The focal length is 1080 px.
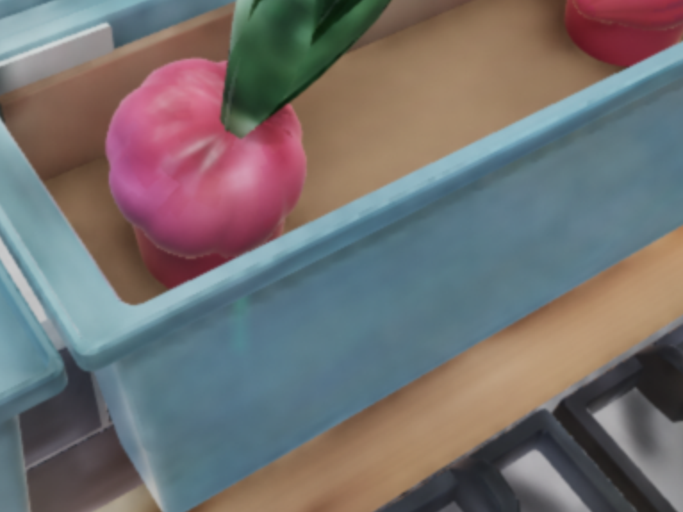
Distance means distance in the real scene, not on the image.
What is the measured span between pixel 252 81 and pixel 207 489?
0.443 ft

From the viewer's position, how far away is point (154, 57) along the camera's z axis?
0.899ft

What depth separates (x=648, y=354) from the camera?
1.205 feet

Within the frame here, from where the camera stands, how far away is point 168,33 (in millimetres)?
273

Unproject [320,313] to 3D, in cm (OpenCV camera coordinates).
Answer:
(-0.5, 1.3, 25.2)

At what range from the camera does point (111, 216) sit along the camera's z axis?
277 millimetres

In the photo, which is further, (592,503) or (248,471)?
(592,503)

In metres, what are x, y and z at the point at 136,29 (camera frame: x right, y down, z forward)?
(-0.051, -0.057, 0.270)

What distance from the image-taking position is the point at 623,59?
0.32 meters

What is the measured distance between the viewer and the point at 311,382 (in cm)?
28.1

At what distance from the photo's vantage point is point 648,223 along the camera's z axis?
35.1cm

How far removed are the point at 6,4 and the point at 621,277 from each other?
0.26 meters

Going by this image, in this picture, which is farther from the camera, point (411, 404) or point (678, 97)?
point (411, 404)

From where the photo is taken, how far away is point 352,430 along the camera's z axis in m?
0.38

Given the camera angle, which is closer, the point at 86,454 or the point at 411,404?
the point at 86,454

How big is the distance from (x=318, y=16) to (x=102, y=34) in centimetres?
8.8

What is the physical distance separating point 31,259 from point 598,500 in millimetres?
212
